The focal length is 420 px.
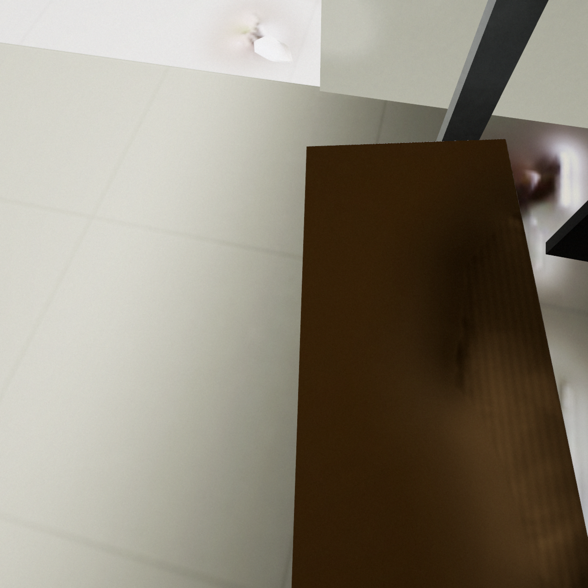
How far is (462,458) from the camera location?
31.6 centimetres

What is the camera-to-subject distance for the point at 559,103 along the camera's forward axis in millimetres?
654

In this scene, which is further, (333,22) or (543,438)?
(333,22)

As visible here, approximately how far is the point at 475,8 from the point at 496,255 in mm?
396

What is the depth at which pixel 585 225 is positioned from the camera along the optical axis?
1.710 ft

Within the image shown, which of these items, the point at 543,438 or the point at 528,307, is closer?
the point at 543,438

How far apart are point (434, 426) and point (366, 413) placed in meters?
0.053

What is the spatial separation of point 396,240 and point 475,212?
8.4 centimetres

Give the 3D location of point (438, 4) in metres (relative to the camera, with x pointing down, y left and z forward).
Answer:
(-0.395, -0.198, 0.567)

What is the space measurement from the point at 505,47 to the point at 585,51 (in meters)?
0.256

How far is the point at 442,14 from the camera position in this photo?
0.577 m

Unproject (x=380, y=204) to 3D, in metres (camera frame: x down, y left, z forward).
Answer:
(-0.089, -0.085, 0.412)

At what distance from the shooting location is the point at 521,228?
0.394 m

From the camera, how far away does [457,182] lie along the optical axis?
0.418 meters

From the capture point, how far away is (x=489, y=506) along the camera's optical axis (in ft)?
0.994

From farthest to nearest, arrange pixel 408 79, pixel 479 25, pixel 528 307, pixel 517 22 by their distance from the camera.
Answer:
pixel 408 79 > pixel 479 25 > pixel 517 22 > pixel 528 307

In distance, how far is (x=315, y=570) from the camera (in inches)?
11.48

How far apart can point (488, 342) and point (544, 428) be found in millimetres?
76

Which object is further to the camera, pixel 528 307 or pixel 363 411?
pixel 528 307

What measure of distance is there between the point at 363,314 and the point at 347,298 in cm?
2.1

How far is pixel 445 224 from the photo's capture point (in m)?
0.399

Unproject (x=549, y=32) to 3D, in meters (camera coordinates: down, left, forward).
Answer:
(-0.356, -0.348, 0.566)

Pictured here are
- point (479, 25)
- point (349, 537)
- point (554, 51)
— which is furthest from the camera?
point (554, 51)
